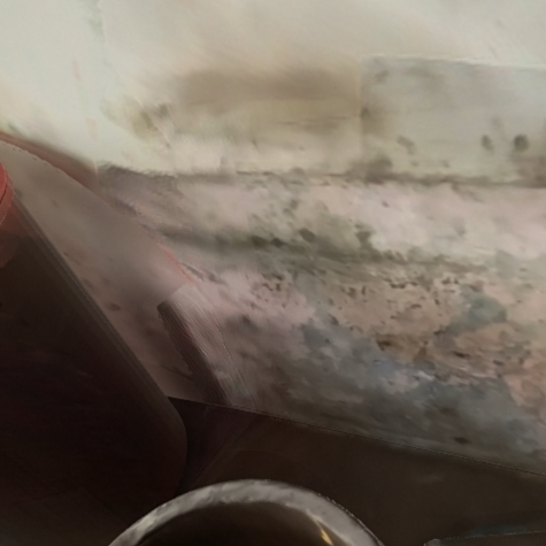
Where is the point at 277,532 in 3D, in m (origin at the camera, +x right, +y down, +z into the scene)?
(0.002, 0.093, 0.194)

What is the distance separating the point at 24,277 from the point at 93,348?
0.056 meters

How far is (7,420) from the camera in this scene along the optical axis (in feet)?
0.803

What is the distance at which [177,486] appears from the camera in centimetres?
34.9

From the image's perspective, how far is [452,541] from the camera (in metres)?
0.245

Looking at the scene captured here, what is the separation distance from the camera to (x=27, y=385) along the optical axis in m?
0.247

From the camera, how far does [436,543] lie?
0.247m

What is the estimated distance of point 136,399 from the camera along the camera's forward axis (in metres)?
0.314

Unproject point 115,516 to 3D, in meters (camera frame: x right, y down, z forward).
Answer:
(-0.086, 0.136, 0.310)

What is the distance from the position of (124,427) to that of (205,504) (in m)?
0.134

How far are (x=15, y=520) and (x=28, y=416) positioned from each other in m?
0.064

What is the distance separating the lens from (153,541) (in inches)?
7.16

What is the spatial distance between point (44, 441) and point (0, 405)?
0.105ft

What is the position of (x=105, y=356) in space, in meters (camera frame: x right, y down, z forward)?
(-0.086, 0.044, 0.292)

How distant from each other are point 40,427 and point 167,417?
0.103m

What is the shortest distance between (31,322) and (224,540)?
0.407 feet

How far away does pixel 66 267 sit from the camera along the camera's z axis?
28.4 centimetres

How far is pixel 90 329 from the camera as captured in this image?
28.4cm
